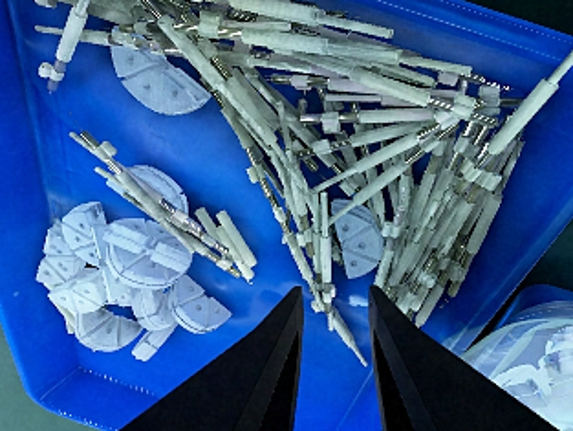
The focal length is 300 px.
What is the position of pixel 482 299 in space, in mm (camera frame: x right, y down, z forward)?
(80, 33, 116)

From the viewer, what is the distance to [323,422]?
24.6 centimetres

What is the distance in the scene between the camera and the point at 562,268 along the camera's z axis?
12.7 cm

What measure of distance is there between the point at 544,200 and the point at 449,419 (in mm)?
86

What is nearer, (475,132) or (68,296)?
(475,132)

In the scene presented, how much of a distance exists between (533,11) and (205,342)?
25.0 cm

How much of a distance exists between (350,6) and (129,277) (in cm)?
15.4

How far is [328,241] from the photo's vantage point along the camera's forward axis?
13.4 centimetres

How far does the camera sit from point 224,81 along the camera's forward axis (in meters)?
0.10

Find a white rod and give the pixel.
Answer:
(328, 287)

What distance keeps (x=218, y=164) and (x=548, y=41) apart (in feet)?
0.43

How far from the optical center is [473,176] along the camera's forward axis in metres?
0.10

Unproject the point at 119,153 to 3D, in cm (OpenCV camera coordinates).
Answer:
(-8.0, -3.3, 16.3)

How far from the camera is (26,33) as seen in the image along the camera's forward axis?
0.14 metres

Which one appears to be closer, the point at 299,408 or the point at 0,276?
the point at 0,276

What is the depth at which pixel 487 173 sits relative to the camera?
0.324ft

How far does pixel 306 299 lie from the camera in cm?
18.2

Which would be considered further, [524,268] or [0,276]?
[0,276]
